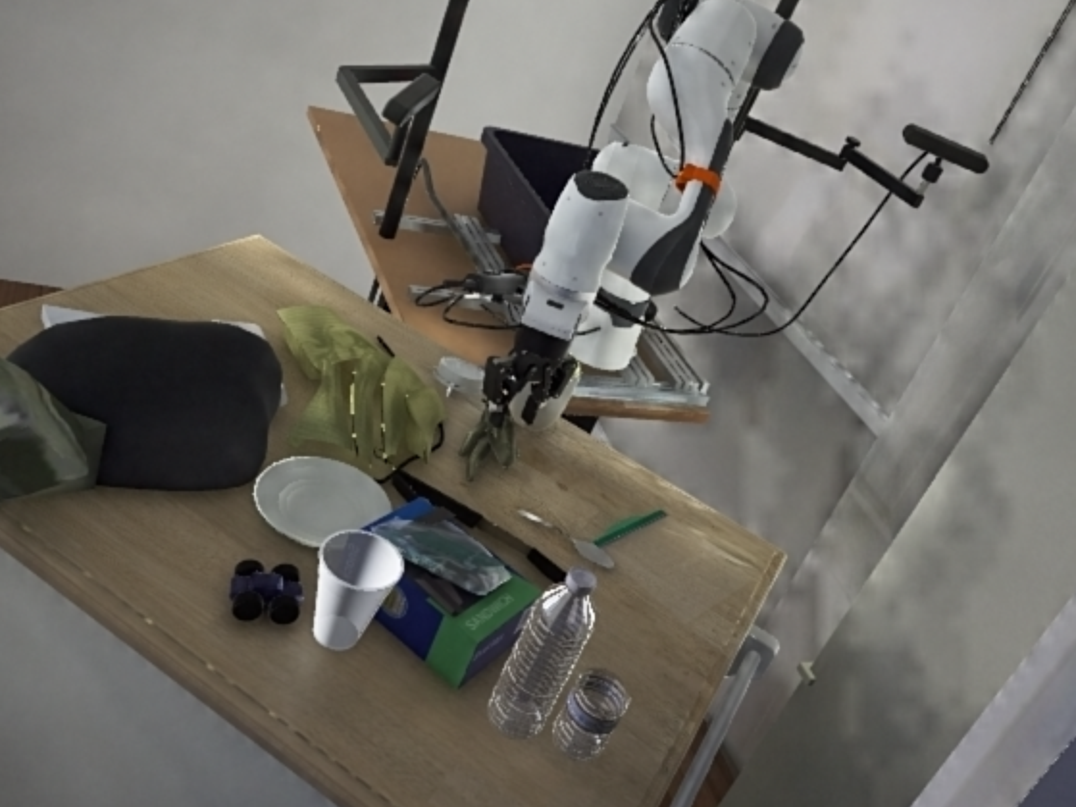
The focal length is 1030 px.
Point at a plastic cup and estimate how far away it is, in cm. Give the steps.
Location: (368, 565)
Edges: (354, 644), (364, 531)
Span in the image = √((364 - 354)² + (644 - 531)²) = 113 px
Actual span ≈ 12.0 cm
Distance = focal length × actual span / span in the image = 1030 × 12.0 / 113 = 109.4 cm
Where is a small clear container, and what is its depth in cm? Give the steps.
Location: (584, 725)
Edges: (567, 758), (613, 672)
Span in the image = √((613 - 567)² + (758 - 672)²) = 98 px
Actual span ≈ 9.8 cm
Distance = focal length × actual span / span in the image = 1030 × 9.8 / 98 = 103.0 cm
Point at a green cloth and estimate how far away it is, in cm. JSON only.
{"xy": [401, 391], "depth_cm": 147.4}
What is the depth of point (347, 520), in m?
1.26
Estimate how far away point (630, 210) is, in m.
1.31
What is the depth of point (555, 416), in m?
1.57
